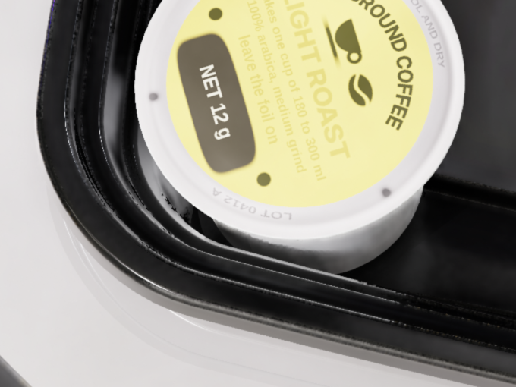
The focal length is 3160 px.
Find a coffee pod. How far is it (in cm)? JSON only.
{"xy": [234, 98], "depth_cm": 48.2}
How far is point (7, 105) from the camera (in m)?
0.538
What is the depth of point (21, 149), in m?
0.535
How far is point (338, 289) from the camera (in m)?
0.482
